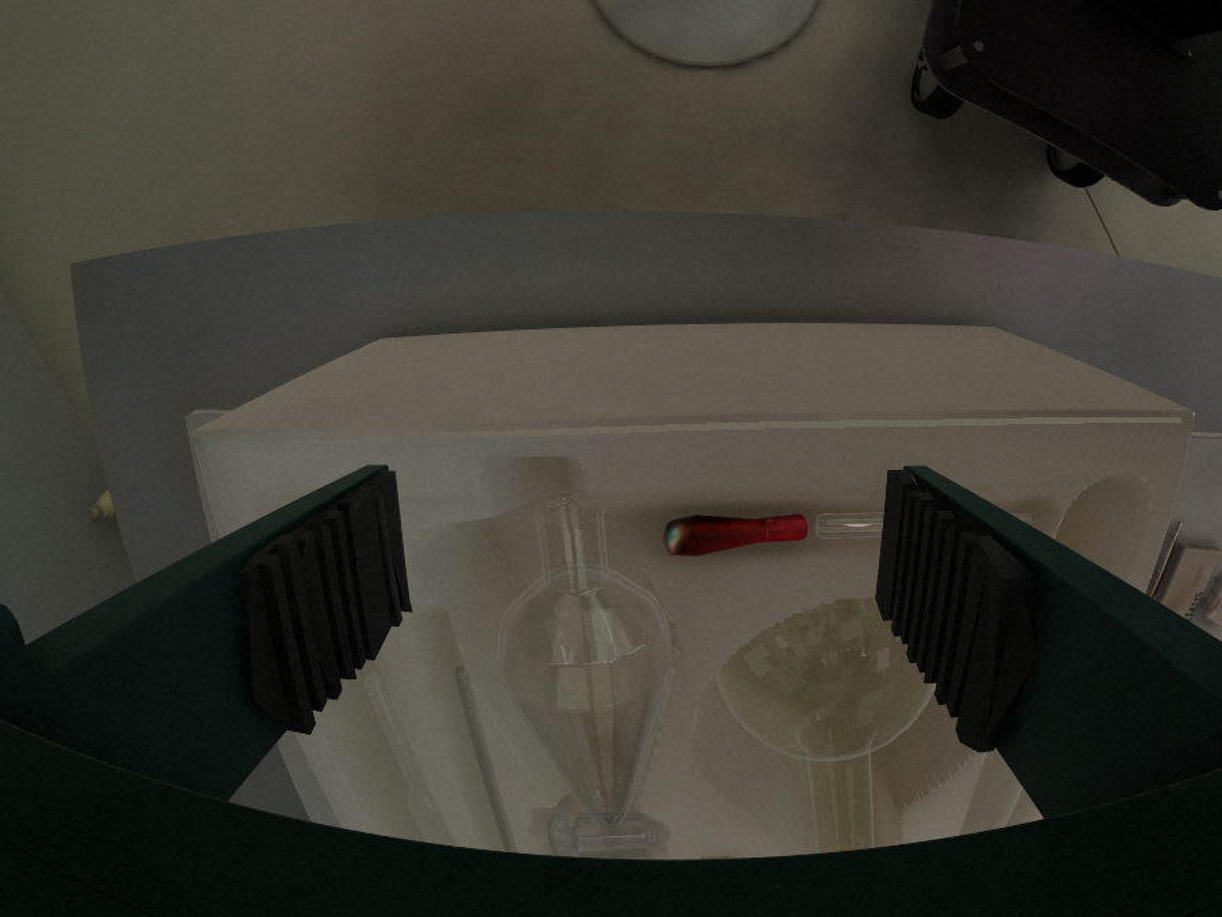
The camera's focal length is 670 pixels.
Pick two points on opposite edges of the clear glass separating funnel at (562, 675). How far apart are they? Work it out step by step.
Real size ≈ 5.2 cm
Endpoints: (497, 669), (671, 685)
Size in the image = sqrt((671 - 497)^2 + (685 - 669)^2) = 175 px
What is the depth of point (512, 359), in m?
0.248
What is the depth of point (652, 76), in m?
0.939
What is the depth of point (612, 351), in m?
0.255
